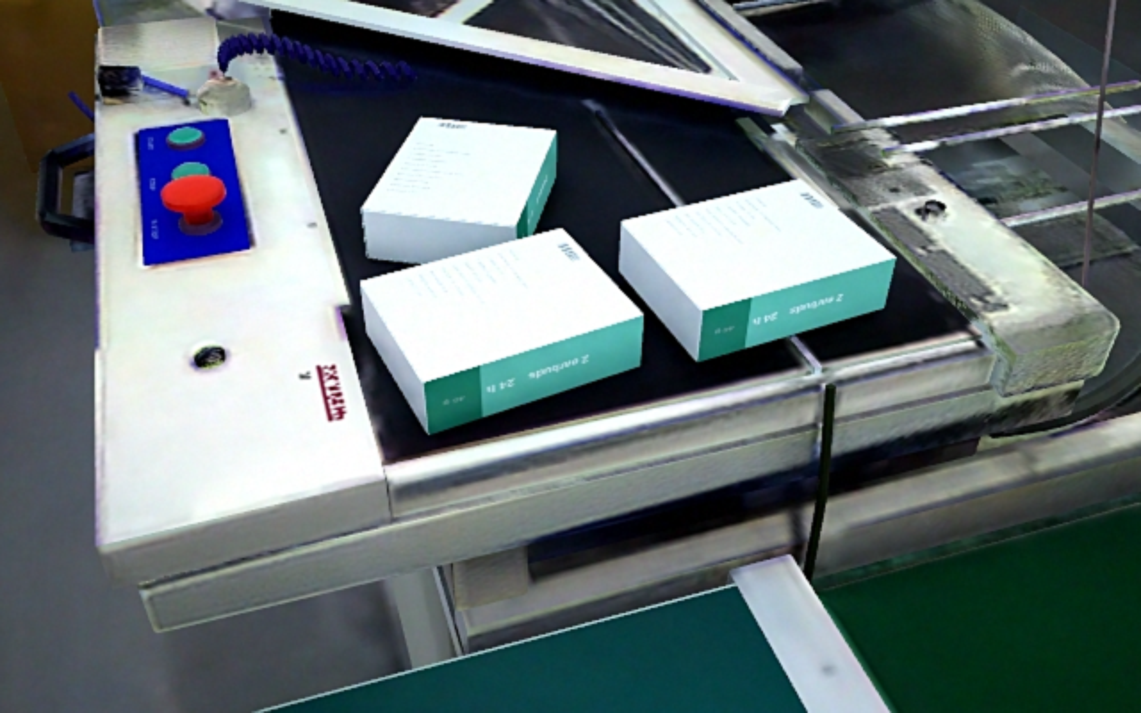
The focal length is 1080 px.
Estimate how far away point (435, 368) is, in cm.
54.2
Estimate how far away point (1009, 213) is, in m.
1.14
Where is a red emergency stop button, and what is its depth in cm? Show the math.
Position in the image: (198, 196)
Endpoints: (162, 199), (222, 199)
Size in pixels = 222 - 162 = 60 px
Real size: about 3.6 cm
Distance from the camera = focal length * real size / size in pixels = 1080 * 3.6 / 60 = 64.8 cm
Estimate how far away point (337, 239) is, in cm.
70.1
